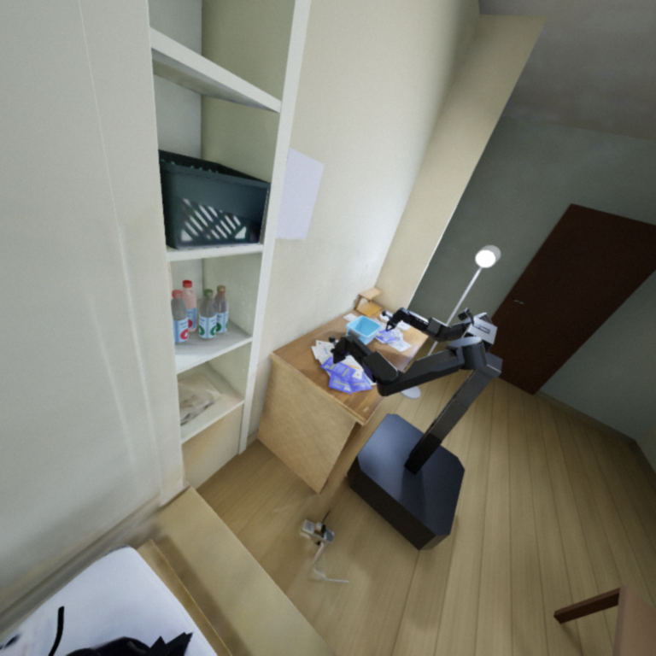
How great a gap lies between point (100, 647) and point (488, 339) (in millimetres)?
1468

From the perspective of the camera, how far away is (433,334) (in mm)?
1695

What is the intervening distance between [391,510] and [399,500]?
0.318 feet

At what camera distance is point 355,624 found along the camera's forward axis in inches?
45.65

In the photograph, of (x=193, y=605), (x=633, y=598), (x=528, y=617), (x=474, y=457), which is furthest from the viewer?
(x=474, y=457)

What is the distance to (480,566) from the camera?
148.7 cm

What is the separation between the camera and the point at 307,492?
1.576 metres

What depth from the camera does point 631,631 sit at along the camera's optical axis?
3.340ft

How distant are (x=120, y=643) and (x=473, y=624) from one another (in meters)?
1.585

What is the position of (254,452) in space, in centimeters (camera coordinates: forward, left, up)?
(169.7, 48.9, -83.2)

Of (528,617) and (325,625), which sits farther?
(528,617)

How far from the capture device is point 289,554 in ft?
4.275

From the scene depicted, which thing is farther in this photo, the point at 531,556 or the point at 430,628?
the point at 531,556

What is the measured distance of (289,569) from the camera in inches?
49.49

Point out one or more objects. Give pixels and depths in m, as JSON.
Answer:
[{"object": "wooden desk stand", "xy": [368, 309], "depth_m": 2.169}]

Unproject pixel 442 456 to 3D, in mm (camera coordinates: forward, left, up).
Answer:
(1755, -789, -890)

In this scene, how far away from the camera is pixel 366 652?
3.608 ft

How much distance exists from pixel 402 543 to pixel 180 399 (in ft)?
4.892
